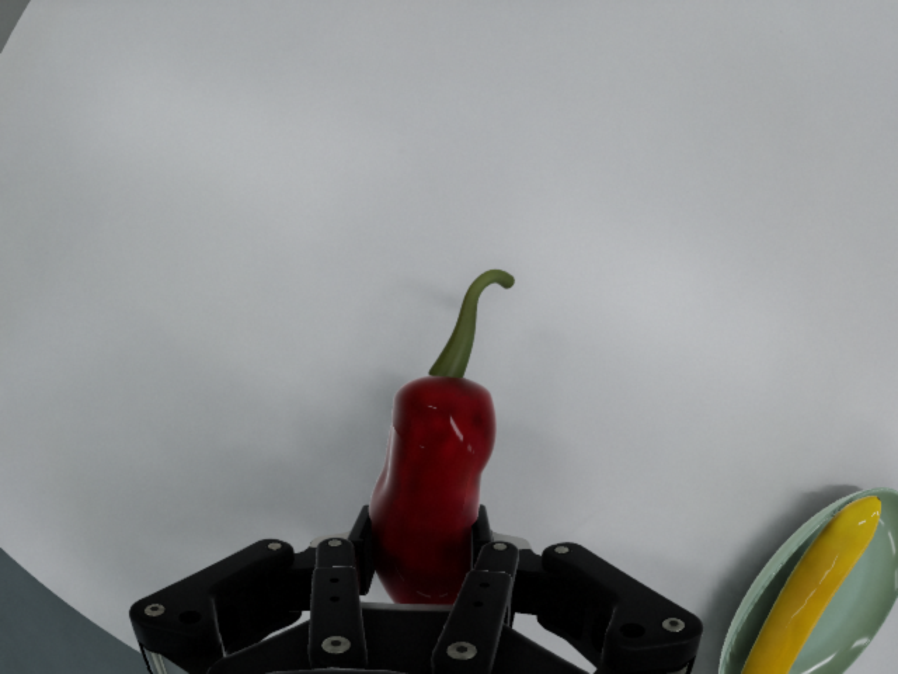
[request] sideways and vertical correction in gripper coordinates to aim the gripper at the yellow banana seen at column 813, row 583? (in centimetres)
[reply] 23.2 centimetres right, then 7.3 centimetres down.
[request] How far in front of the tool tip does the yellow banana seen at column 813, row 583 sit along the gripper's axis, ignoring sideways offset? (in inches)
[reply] 0.5 inches.
